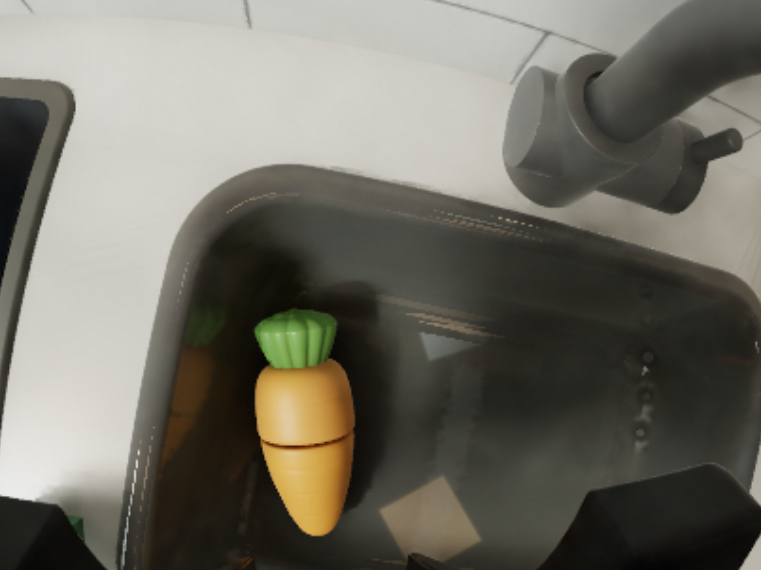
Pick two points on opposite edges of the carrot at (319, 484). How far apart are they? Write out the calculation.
Physical size ≈ 2.8 cm
Endpoints: (275, 488), (349, 482)
Apparent size = √((349 - 275)² + (488 - 482)²) = 74 px
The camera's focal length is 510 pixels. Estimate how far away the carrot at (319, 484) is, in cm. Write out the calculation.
Distance from the camera = focal length × physical size / apparent size = 510 × 2.8 / 74 = 19.3 cm
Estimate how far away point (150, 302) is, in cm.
16.1
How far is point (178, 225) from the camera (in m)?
0.164
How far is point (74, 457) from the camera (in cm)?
15.3
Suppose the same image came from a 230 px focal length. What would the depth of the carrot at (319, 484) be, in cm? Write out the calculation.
Distance from the camera = focal length × physical size / apparent size = 230 × 2.8 / 74 = 8.7 cm
